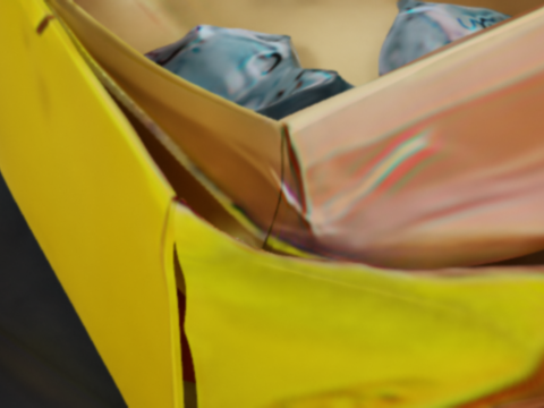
Checking point <260, 348> against point <20, 370>, the farther from the camera turns out to be point <20, 370>.
Relative to the camera, point <506, 92> sits at a depth of forty-seven centimetres.
The distance from the camera to point <367, 170> is forty-six centimetres.
The depth of point <137, 71> is forty-eight centimetres.
From the viewpoint of this photo, point <448, 220> is forty-eight centimetres away.
